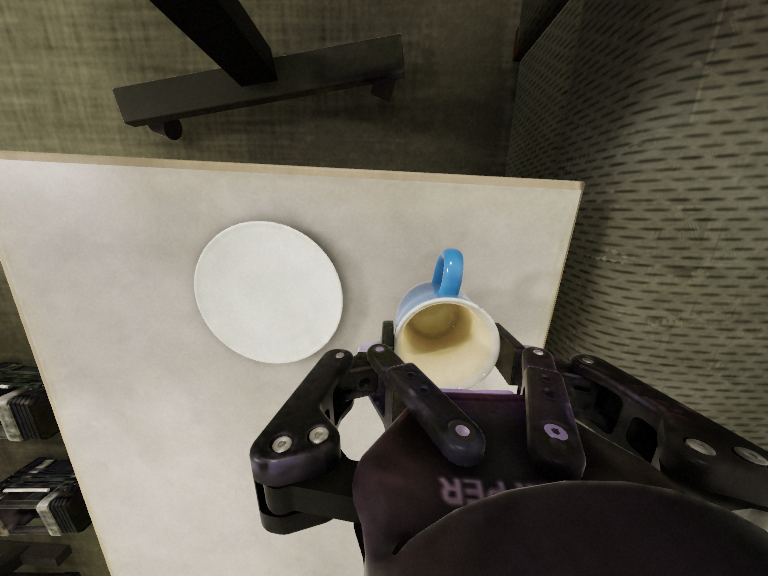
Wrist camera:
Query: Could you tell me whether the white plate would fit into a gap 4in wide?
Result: no
